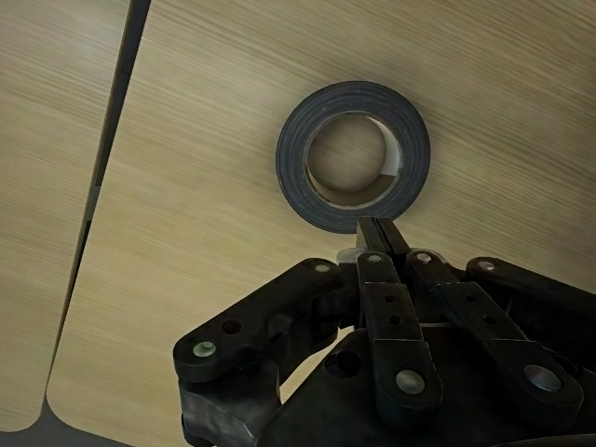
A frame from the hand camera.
(1) Depth order question: does the dark tape roll at (314, 115) come after point (456, 413) going away from the camera?
Solution: Yep
(2) Depth order question: does point (241, 285) come after point (273, 399) going away from the camera?
Solution: Yep
(3) Estimate how far from the lens point (12, 203) is. (in centimetres)
Solution: 38.0
